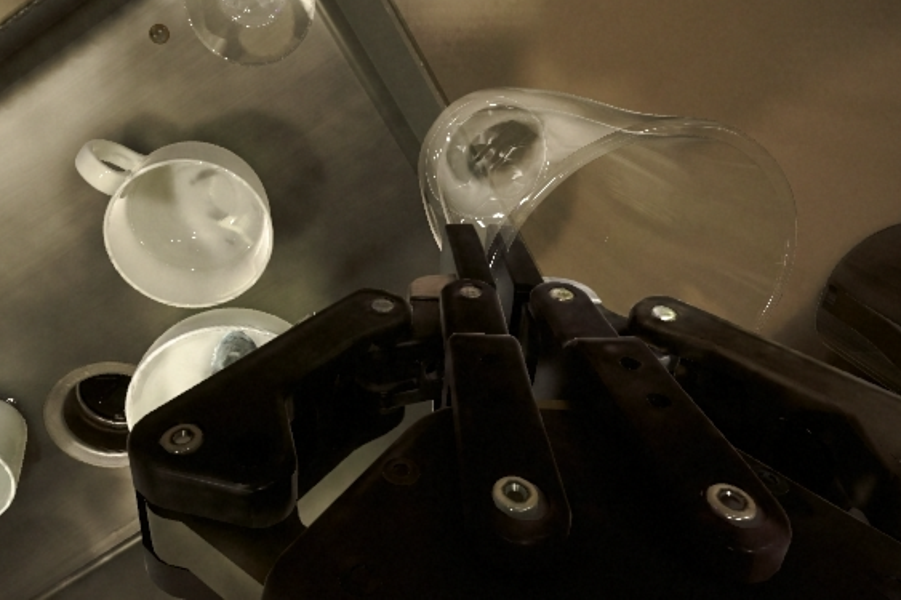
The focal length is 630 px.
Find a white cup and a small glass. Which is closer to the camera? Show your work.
White cup: pixel (192, 237), depth ≈ 46.6 cm
Small glass: pixel (248, 7), depth ≈ 42.0 cm
Comparison: 42.0 < 46.6
Closer to the camera: small glass
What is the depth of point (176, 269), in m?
0.473
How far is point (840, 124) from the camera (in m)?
0.343
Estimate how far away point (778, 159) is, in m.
0.345
